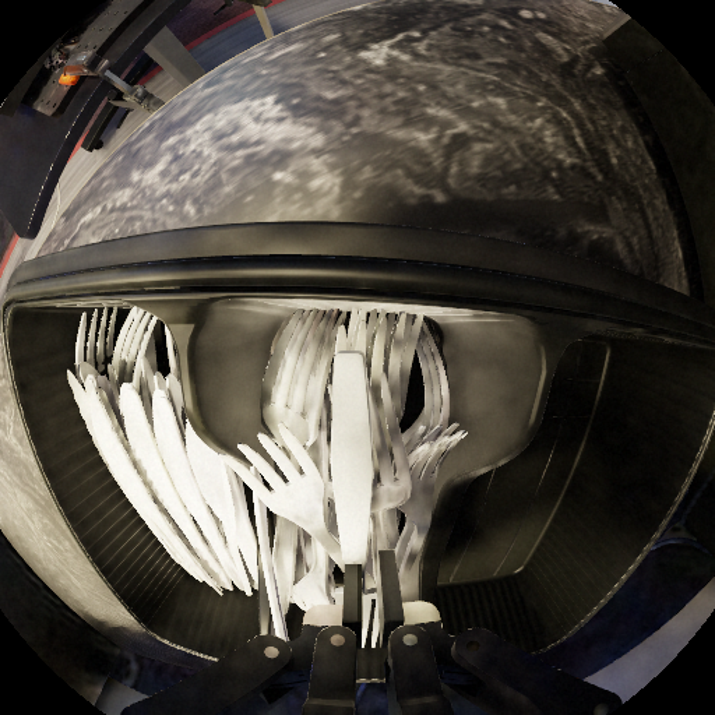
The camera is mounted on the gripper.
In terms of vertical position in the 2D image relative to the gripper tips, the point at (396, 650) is further down.
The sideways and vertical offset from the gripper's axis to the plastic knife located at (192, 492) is 3 inches left and 1 inch up.
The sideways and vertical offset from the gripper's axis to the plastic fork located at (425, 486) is 1 inch right and 1 inch up.
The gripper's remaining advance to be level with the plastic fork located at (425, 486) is 1 inch.
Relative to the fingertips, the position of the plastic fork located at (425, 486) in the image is higher.
